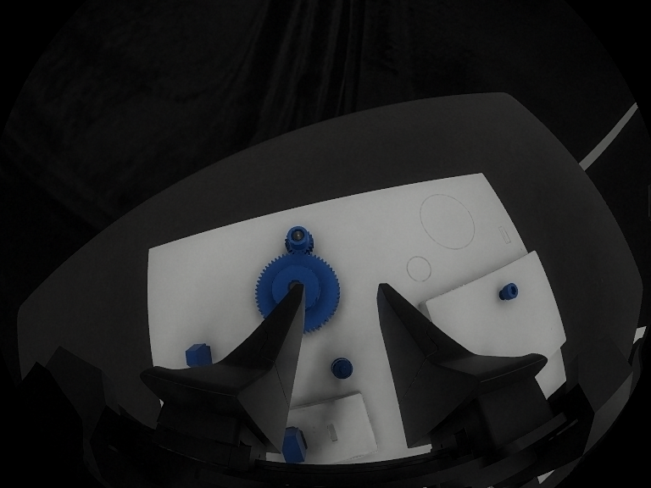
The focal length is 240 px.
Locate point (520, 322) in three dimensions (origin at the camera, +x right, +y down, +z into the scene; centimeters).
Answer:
(16.9, 6.8, 14.8)

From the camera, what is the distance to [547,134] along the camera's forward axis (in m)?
0.314

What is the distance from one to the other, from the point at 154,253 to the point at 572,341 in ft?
1.559

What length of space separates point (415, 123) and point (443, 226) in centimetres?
17.1

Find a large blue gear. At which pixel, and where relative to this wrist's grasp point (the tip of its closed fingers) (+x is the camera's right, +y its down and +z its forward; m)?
(328, 285), offset (-0.006, 0.007, 0.057)

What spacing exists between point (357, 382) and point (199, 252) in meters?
0.170

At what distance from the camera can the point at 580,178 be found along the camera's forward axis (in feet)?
0.867

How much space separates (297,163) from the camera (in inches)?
9.60

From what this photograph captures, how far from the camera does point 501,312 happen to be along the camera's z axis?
0.501 feet

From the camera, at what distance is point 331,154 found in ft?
0.820

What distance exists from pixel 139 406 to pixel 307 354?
0.179 metres

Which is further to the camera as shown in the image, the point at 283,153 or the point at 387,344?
the point at 283,153

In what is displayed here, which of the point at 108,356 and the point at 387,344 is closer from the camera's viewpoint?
the point at 387,344

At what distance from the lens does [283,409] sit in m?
0.070

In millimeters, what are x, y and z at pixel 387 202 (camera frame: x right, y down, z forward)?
(58, -38, 212)

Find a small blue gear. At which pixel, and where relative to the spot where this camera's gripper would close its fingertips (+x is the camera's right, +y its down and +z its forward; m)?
[296,246], offset (-0.030, -0.022, 0.062)

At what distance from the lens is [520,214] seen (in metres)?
0.220

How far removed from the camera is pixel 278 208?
0.219 m

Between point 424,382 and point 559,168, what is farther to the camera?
point 559,168
